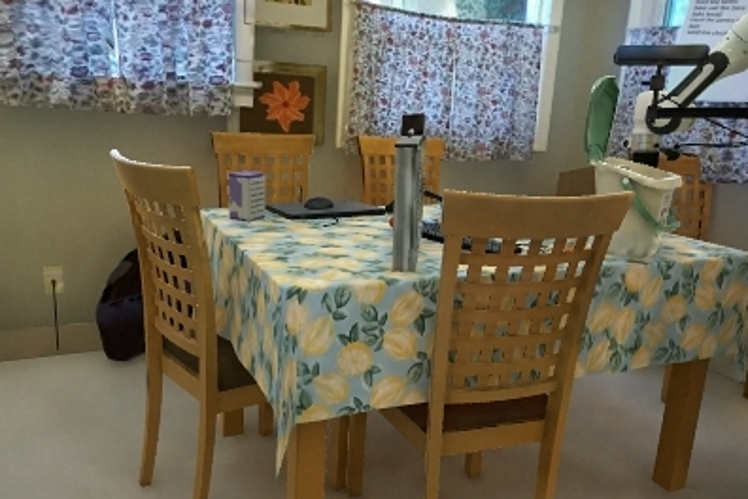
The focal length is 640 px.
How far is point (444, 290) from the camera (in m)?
1.278
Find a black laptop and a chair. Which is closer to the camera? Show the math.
Black laptop: at (288, 208), depth ≈ 199.8 cm
Chair: at (206, 354), depth ≈ 150.7 cm
Comparison: 150.7 < 199.8
Closer: chair
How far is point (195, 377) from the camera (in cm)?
164.4
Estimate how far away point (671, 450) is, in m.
1.923
